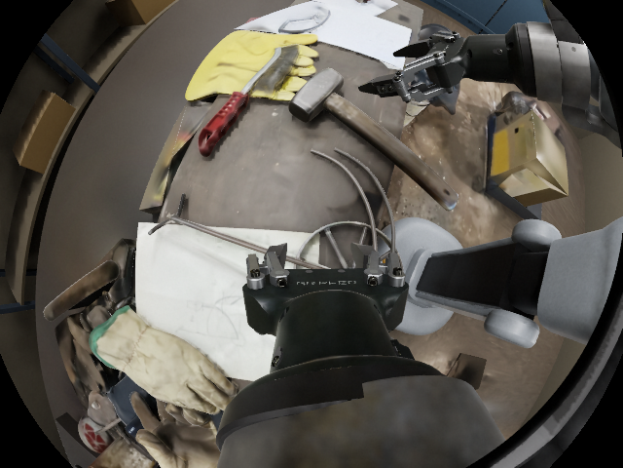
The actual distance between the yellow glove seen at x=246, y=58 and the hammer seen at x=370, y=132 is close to 0.27 m.
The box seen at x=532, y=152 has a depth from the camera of 0.76 m.
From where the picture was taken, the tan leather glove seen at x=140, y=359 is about 0.22 m away.
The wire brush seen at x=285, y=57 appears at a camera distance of 0.32 m.
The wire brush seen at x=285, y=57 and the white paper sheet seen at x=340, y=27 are 0.18 m apart.
